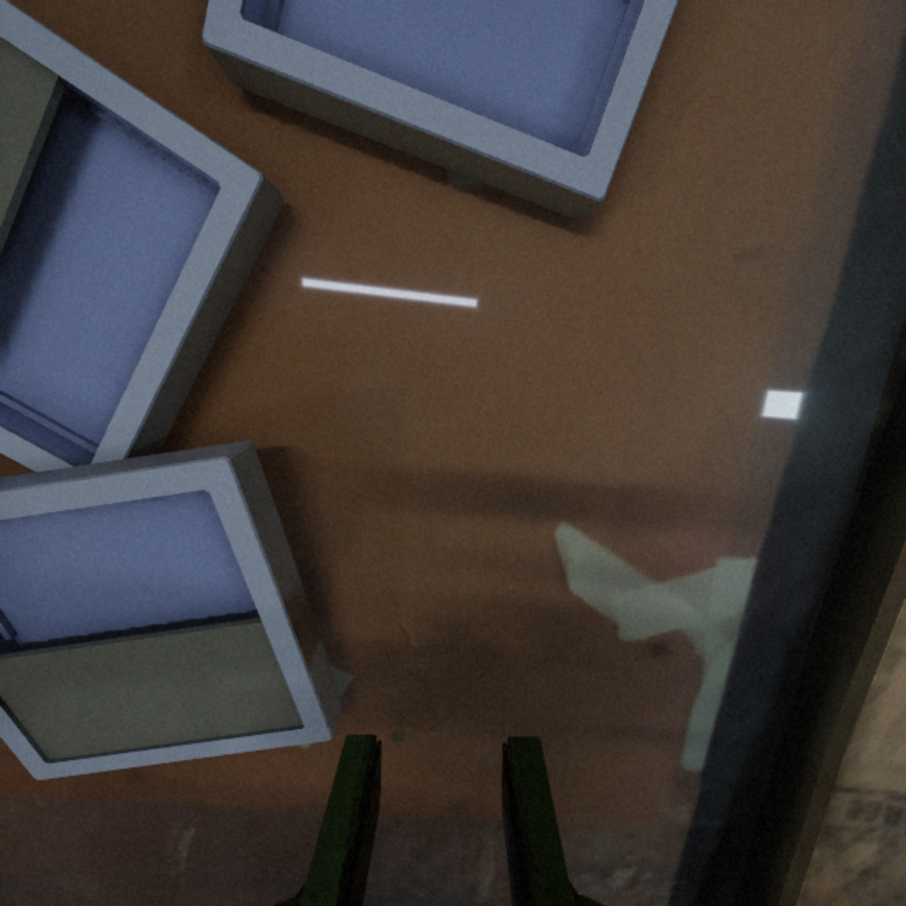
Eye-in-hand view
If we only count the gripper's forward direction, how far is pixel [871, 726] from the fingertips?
5.0 cm.
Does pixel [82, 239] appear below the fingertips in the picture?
No.
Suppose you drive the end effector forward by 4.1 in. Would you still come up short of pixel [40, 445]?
No.
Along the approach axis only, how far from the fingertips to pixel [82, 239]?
6.9 cm.
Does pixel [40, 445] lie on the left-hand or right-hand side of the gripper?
Left.
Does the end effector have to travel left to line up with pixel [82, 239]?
Yes.
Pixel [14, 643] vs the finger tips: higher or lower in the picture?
Higher.
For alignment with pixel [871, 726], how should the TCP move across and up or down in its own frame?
Right 16.7 cm; down 4.5 cm.
